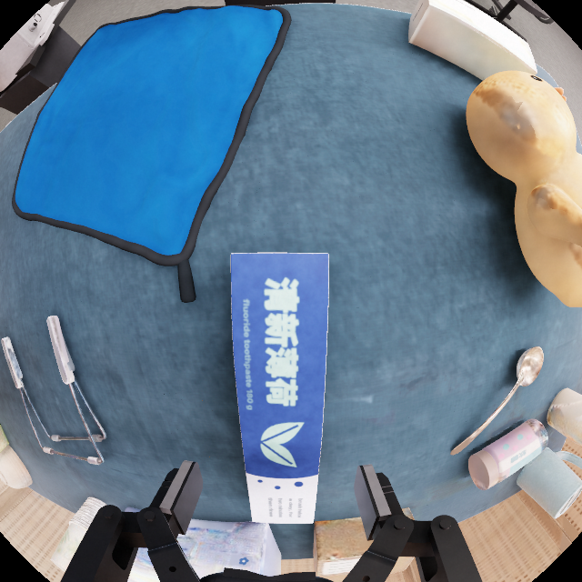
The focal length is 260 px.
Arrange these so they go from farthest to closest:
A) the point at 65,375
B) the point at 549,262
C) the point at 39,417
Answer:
the point at 39,417, the point at 65,375, the point at 549,262

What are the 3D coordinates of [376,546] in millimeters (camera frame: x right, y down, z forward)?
(31, 92, 58)

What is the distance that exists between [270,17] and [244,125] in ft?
0.496

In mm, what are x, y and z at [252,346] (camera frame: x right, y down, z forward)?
(-22, 31, 145)

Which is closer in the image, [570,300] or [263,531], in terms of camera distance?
[570,300]

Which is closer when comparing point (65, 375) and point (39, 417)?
point (65, 375)

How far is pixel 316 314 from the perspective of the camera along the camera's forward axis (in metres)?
0.142

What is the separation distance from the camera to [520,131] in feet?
0.335

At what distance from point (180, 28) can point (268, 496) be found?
459 mm

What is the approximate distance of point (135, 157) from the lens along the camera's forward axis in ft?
0.572

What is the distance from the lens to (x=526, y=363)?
192 mm

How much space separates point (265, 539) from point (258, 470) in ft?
0.476

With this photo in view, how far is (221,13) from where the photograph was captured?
5.94 inches

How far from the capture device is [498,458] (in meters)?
0.170

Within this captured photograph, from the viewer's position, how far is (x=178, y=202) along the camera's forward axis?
0.586ft

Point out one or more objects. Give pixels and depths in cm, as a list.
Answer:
- yellow plush toy [516, 125]: 10.2 cm
- blue cloth [191, 92]: 16.6 cm

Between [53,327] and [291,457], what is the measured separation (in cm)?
25.4

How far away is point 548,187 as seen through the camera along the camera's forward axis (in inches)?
4.16
